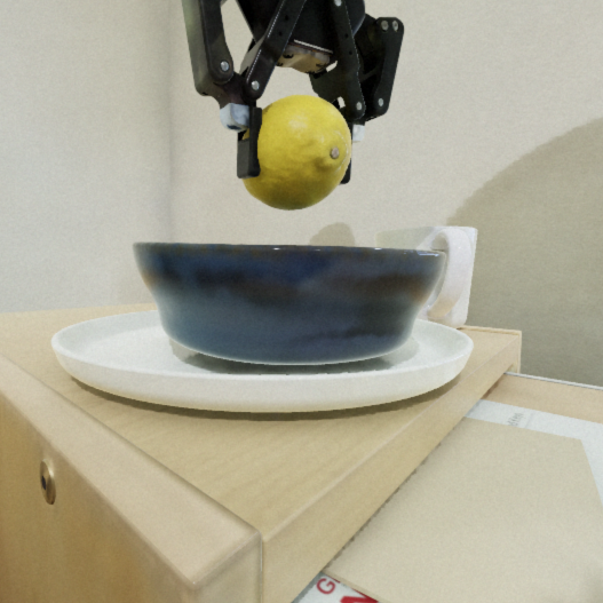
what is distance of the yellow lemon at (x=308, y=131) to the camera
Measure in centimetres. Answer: 19.0
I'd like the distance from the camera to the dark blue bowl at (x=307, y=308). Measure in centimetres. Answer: 14.8
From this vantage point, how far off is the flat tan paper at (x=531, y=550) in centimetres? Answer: 12.3
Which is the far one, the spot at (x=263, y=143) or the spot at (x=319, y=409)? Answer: spot at (x=263, y=143)
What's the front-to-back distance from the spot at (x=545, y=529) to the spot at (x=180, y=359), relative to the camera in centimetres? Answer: 6.3
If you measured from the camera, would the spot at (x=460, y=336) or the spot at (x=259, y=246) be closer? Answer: spot at (x=259, y=246)
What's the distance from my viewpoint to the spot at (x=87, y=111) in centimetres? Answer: 67.5
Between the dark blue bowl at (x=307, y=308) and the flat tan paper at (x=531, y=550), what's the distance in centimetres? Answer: 10.2
